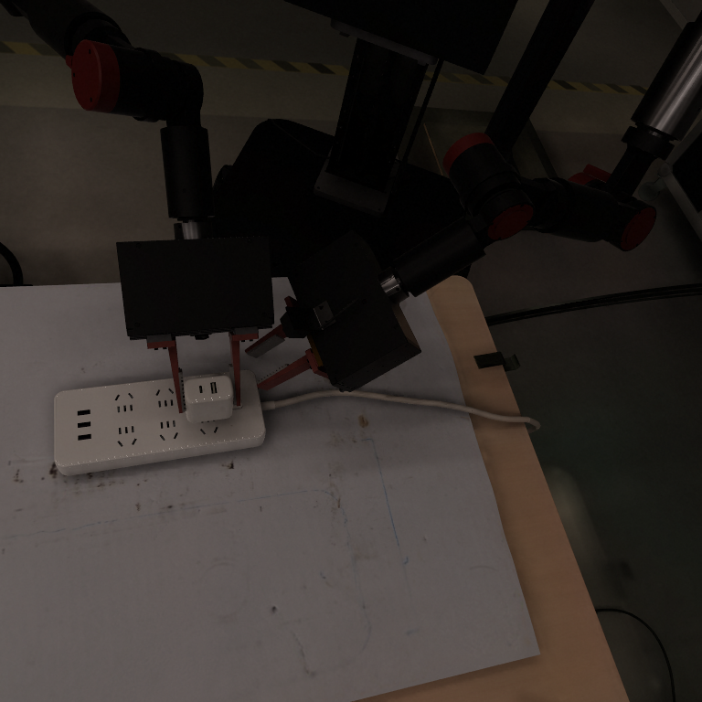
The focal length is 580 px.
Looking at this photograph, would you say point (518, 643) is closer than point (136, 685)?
No

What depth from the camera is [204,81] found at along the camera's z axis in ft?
6.309

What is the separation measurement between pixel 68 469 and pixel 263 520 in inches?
8.08

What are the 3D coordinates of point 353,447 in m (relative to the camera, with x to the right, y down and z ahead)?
(0.003, 0.114, 0.683)

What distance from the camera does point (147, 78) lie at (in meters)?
0.484

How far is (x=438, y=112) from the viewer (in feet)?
6.891

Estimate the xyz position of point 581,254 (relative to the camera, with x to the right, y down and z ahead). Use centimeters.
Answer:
(75.7, -31.6, 188.7)

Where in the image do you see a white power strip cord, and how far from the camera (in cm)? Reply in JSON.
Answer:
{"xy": [293, 398], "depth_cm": 68.0}

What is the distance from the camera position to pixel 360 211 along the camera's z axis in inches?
52.30

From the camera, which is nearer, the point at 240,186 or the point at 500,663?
the point at 500,663

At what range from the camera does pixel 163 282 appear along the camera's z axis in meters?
0.540

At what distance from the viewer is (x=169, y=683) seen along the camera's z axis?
0.528 metres

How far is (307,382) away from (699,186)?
1743mm

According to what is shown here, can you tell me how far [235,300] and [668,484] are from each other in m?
1.398

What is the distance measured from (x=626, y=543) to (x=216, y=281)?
128.2 cm

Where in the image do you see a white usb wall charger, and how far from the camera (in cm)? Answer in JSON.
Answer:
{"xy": [207, 401], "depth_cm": 56.8}

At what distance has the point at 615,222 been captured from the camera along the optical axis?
2.150ft

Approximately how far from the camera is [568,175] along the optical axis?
6.834 feet

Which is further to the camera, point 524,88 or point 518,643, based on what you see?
point 524,88
